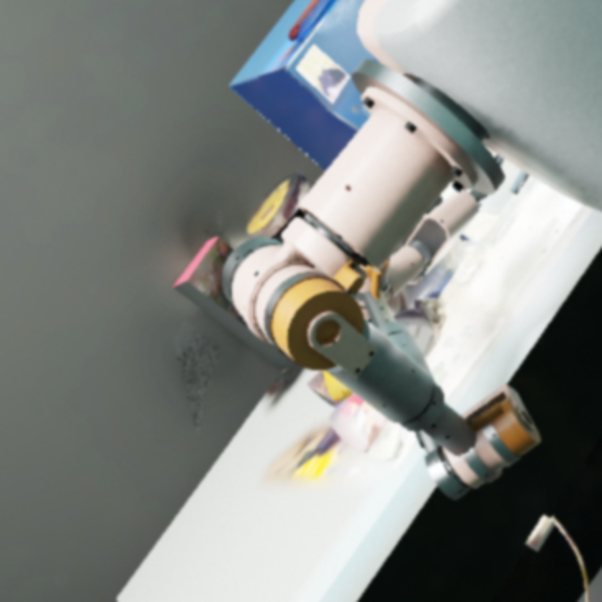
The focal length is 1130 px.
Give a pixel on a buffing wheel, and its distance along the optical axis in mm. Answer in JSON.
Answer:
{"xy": [272, 209], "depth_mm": 1908}

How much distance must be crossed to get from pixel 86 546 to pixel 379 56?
1.436 metres

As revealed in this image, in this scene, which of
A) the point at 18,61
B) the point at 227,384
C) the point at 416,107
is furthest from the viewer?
the point at 227,384

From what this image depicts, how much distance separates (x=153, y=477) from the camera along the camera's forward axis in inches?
87.66

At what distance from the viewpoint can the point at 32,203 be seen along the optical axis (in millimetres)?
2109

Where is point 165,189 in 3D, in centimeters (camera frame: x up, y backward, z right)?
(21.0, -218.9, -25.6)

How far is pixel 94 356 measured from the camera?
2169 mm

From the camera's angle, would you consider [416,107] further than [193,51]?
No

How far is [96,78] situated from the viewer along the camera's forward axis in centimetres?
213.0

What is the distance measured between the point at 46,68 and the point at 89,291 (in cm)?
41.0

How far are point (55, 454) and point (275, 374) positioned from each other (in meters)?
0.455

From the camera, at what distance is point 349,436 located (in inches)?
69.97

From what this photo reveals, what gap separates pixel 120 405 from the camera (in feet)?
7.196

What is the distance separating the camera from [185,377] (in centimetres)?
223.2

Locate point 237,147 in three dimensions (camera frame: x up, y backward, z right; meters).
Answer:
(0.298, -2.230, -0.121)

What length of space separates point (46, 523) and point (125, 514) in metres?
0.148

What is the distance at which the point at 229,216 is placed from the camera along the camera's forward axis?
2236 mm

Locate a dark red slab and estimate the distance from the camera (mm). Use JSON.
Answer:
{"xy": [305, 20], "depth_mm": 1776}

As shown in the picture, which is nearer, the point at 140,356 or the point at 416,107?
the point at 416,107
